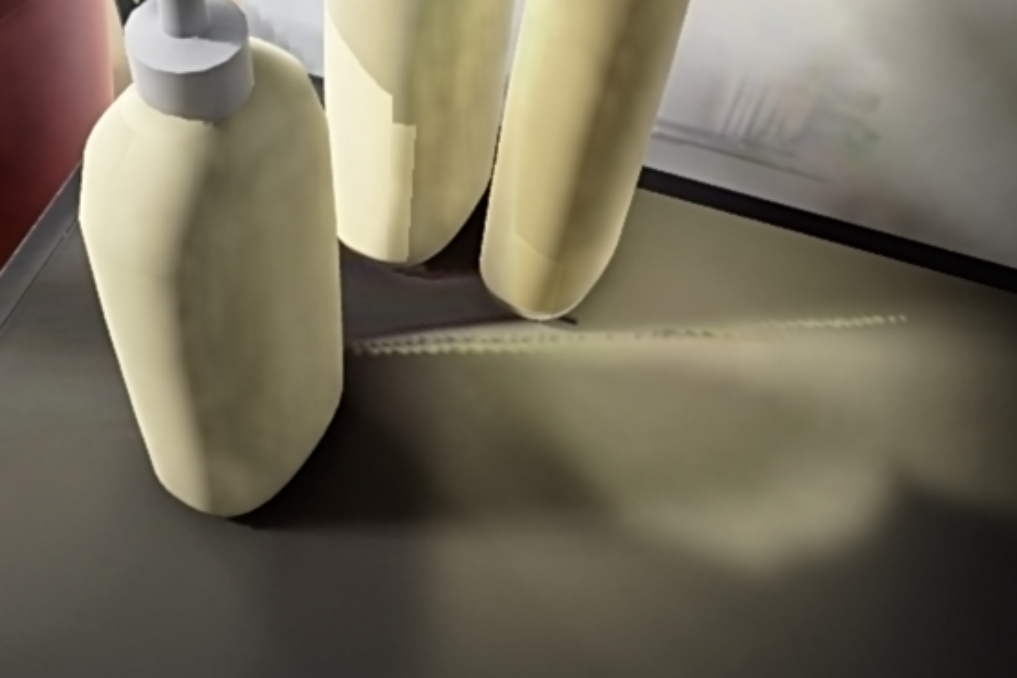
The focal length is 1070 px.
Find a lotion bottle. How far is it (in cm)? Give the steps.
Location: (239, 261)
Endpoints: (80, 215), (331, 154)
Span in pixels = √((331 − 80)² + (215 − 154)²) = 258 px
Real span ≈ 5.9 cm
Distance = focal length × real span / span in pixels = 1070 × 5.9 / 258 = 24.5 cm
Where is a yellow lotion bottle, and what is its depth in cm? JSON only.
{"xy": [594, 22], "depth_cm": 27.7}
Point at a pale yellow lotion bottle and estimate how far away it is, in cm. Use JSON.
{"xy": [429, 4], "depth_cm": 29.7}
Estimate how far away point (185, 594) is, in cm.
32.2
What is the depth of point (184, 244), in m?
0.23
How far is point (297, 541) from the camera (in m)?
0.33
